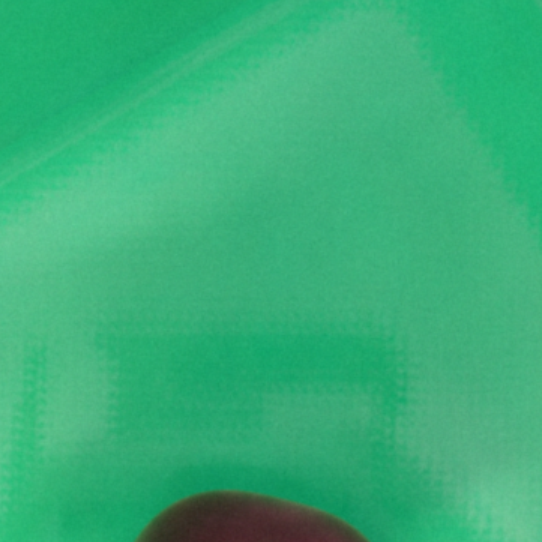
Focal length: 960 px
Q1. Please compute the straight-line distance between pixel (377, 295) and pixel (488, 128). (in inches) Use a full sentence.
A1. The actual distance between pixel (377, 295) and pixel (488, 128) is close to 1.5 inches.

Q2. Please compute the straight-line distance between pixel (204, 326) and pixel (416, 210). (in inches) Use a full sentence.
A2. The actual distance between pixel (204, 326) and pixel (416, 210) is close to 1.8 inches.

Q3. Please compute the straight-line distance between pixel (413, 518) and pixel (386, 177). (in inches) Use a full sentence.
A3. The actual distance between pixel (413, 518) and pixel (386, 177) is close to 2.6 inches.

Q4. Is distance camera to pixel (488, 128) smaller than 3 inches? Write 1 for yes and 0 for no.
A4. 0

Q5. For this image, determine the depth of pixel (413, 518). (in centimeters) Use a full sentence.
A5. Seen from the camera, pixel (413, 518) lies at a depth of 17.8 centimeters.

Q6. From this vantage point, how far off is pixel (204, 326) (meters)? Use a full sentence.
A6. The camera is separated from pixel (204, 326) by 0.179 meters.

